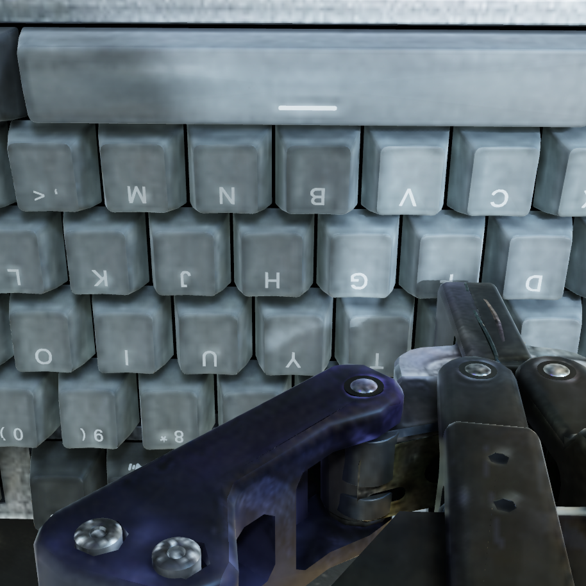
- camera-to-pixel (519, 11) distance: 159 mm
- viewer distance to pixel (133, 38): 155 mm
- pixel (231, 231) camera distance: 185 mm
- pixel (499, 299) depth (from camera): 155 mm
